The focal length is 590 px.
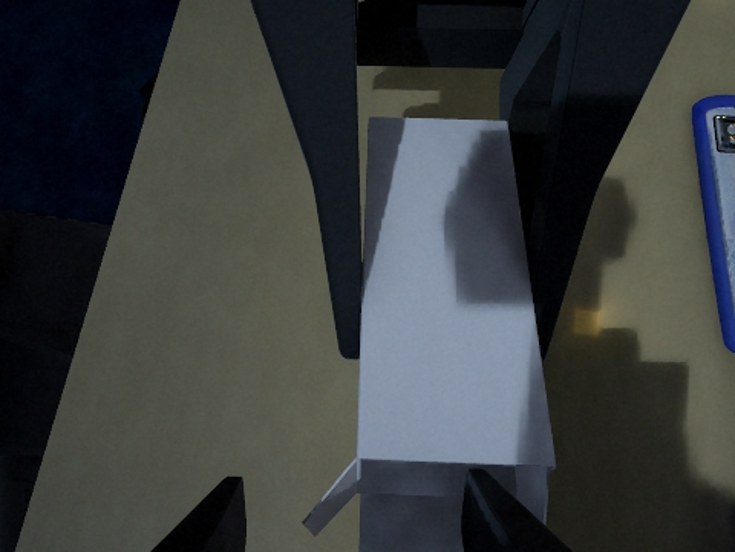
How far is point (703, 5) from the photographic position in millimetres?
317

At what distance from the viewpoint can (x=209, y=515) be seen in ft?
0.289

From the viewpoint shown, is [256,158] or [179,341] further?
[256,158]

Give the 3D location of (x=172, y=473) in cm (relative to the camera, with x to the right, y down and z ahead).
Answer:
(-8.0, 8.1, 24.3)

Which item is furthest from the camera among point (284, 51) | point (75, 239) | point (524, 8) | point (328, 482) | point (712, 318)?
point (75, 239)

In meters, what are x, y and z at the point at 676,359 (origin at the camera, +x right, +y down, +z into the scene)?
(0.133, 0.036, 0.261)

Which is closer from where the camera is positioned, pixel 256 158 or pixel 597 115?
pixel 597 115

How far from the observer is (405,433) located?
0.093 meters

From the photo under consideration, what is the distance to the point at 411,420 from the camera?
94 millimetres

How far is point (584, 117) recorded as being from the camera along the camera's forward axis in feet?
0.323

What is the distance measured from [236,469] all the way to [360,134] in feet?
0.539

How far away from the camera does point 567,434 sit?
0.251 m

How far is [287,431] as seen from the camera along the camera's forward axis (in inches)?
9.78

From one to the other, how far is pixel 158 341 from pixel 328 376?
7.6 centimetres

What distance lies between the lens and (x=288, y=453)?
246 mm

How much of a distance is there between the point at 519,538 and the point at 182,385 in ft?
0.662

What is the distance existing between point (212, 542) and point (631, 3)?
4.02 inches
